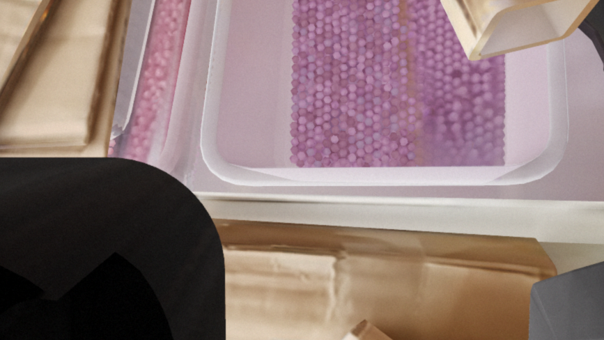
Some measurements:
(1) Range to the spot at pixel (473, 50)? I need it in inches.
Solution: 9 inches.
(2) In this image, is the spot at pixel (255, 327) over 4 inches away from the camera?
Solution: Yes.
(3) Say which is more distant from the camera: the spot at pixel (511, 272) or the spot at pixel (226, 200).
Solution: The spot at pixel (226, 200).
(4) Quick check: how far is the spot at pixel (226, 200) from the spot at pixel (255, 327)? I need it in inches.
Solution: 2 inches.
